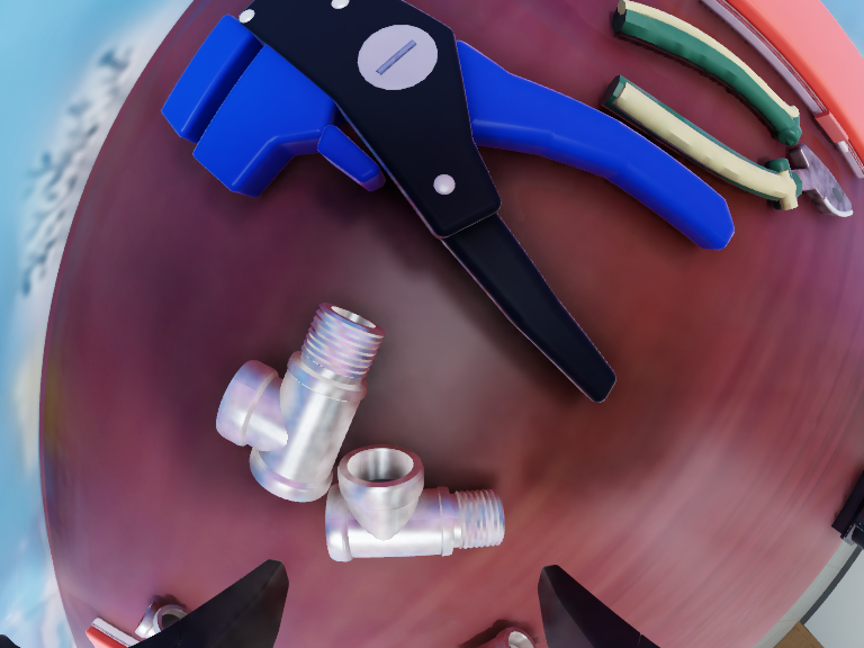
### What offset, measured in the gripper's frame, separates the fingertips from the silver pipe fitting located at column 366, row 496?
Left: 1.2 centimeters, up: 2.2 centimeters and forward: 1.2 centimeters.

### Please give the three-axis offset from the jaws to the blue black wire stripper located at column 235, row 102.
Left: 4.8 centimeters, up: 12.8 centimeters and forward: 1.8 centimeters.

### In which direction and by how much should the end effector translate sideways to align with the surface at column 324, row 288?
Left: 2.6 centimeters.

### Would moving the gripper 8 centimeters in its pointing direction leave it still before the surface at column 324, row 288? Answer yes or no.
No.

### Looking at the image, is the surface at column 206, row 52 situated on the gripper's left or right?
Left.

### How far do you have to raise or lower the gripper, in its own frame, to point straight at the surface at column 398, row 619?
Down: 7.0 centimeters.

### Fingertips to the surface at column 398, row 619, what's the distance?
Approx. 8.0 centimeters.

